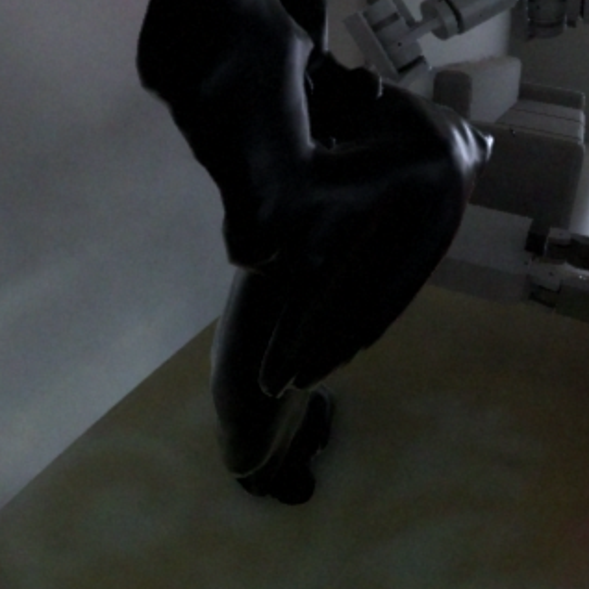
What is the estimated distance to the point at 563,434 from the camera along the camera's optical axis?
0.405m

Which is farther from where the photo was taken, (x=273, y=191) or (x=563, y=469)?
(x=563, y=469)

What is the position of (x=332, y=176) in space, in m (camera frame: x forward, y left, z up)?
(0.196, -0.016, 0.051)

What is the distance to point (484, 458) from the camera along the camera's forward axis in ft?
1.315

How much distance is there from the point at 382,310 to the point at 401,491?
21.6cm

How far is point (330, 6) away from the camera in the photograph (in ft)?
4.723

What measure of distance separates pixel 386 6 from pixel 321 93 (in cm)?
50.6

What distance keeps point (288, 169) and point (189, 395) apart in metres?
0.387

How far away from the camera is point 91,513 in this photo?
0.382 metres

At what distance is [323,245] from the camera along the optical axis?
20.8 cm

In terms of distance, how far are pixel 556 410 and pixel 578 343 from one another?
134 millimetres

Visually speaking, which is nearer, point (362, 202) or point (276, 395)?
point (362, 202)

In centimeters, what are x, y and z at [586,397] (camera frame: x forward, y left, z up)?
(43.9, -32.5, -12.5)

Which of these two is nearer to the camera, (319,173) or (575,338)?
(319,173)

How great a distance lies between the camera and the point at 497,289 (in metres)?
0.430

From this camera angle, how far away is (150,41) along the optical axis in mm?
116

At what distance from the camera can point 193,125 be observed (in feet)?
0.482
